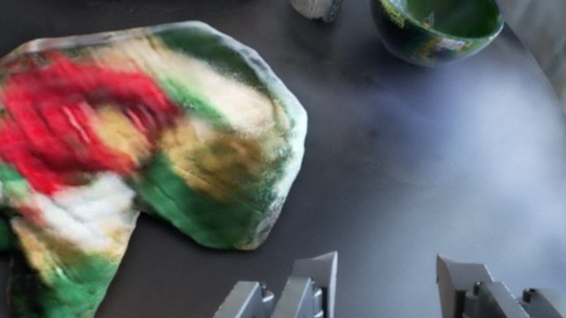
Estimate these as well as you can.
- Within 5 centimetres, is the end effector aimed at the spot at pixel (294, 216)?
- no
- Ignoring left-right and up-down, how far ahead of the fingers along the approach axis is the spot at pixel (294, 216)? Reply in plain English.
- About 21.9 centimetres.
